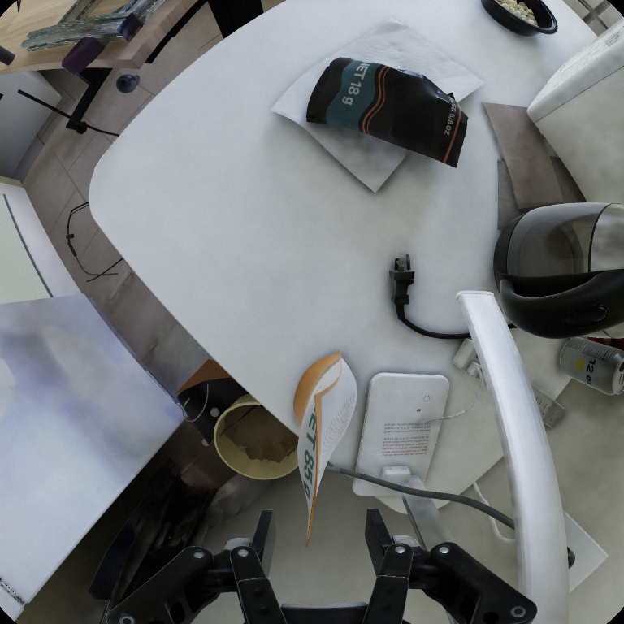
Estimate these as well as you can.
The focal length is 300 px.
the white desk lamp at (529,515) depth (cm)	9.7
the surface at (244,132) depth (cm)	33.0
the silver soda can at (607,368) depth (cm)	24.9
